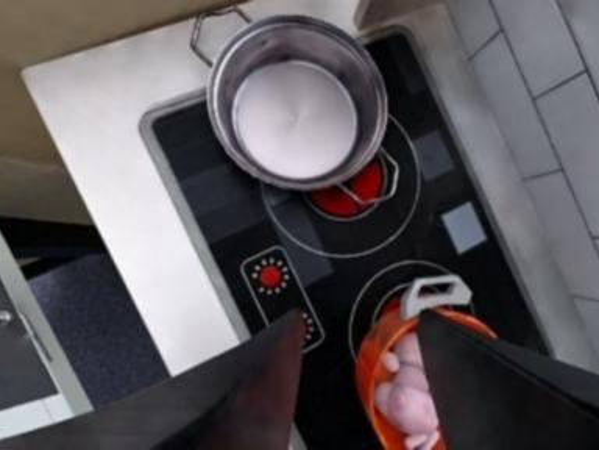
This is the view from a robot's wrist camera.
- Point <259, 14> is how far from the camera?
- I'd say 214 millimeters.
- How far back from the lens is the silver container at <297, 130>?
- Its depth is about 206 millimeters.
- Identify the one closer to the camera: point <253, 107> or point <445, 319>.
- point <445, 319>
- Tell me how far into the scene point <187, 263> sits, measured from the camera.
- Its depth is about 202 millimeters.
